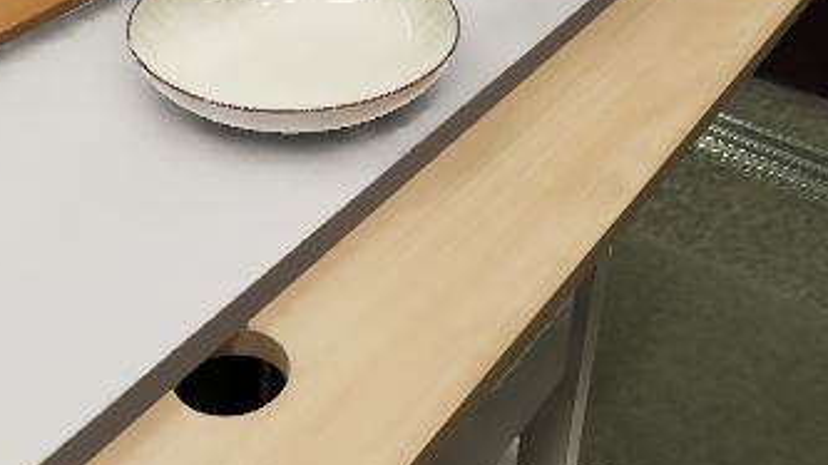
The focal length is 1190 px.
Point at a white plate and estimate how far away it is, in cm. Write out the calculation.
Pixel: (259, 16)
Endpoints: (127, 38), (460, 38)
Size in pixels = 460 - 127 = 333 px
Actual size ≈ 18.1 cm
Depth = focal length × actual size / size in pixels = 1190 × 18.1 / 333 = 64.7 cm
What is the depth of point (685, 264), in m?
1.52
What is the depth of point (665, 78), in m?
0.71
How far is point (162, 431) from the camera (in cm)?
47.2
